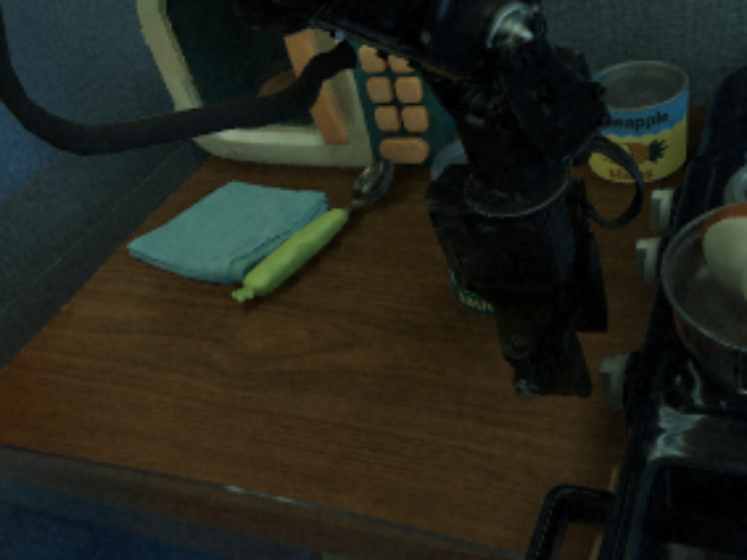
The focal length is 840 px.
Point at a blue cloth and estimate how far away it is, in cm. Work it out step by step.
Pixel: (228, 236)
Edge pixels: (169, 271), (305, 190)
Size in pixels = √((305 − 169)² + (271 − 190)²) = 158 px
Actual size ≈ 11.2 cm
Distance = focal length × actual size / size in pixels = 840 × 11.2 / 158 = 59.5 cm
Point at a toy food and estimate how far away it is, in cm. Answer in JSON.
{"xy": [745, 262], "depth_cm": 34.7}
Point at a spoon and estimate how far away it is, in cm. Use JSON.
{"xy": [362, 191], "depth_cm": 59.8}
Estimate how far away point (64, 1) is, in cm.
77.0
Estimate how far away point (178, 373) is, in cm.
49.5
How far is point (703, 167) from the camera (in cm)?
48.8
